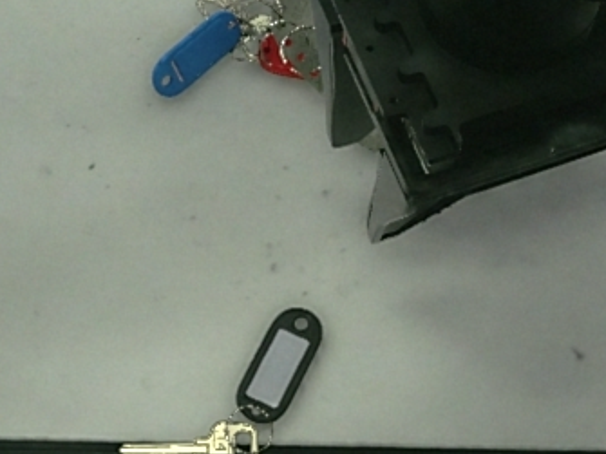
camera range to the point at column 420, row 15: 372 mm
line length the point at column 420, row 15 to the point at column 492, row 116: 41 mm
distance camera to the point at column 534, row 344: 478 mm
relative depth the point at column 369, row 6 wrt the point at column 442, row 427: -86 mm
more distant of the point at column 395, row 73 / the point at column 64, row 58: The point at column 64, row 58
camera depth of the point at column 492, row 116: 360 mm
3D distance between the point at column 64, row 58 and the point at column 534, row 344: 244 mm
